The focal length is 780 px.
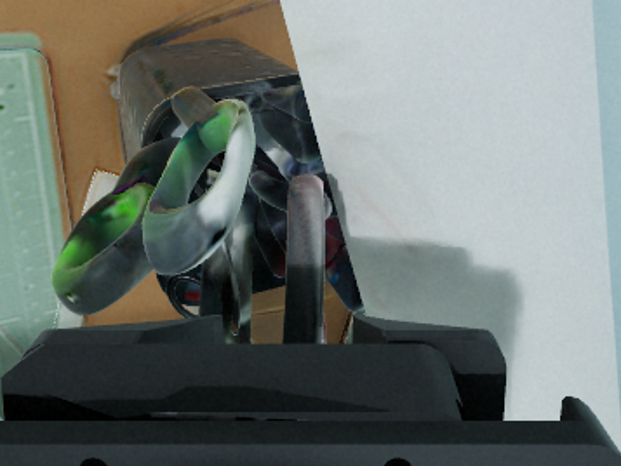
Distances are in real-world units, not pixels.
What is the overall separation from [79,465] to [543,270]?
0.552 feet

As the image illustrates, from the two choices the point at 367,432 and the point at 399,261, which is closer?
the point at 367,432

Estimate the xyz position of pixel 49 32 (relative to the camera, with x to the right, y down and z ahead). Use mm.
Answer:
(-112, -86, 333)

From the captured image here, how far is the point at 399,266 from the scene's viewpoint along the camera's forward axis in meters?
0.285

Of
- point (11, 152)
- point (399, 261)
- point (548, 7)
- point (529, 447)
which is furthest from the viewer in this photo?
point (11, 152)

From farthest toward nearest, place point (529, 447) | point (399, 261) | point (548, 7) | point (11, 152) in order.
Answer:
point (11, 152) > point (399, 261) > point (548, 7) > point (529, 447)

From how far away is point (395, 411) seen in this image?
0.355 feet

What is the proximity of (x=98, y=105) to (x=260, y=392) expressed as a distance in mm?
268

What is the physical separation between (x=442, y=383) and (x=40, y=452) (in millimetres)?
57

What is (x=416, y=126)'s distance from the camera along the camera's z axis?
0.239m

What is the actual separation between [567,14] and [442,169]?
7.0 cm

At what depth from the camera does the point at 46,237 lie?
0.372 meters

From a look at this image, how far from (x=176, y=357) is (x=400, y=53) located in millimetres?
134

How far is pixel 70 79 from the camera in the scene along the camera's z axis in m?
0.346

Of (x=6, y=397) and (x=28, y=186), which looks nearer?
(x=6, y=397)

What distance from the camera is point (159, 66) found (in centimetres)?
31.0

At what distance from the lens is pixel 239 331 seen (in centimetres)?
29.0

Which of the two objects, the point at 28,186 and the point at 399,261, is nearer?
the point at 399,261

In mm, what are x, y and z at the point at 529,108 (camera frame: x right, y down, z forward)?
(59, -33, 206)

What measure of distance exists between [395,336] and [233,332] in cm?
16.3

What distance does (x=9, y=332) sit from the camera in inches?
15.23

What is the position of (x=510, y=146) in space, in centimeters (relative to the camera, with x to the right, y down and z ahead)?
(5.7, -2.4, 21.8)

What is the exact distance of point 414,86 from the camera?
230 mm
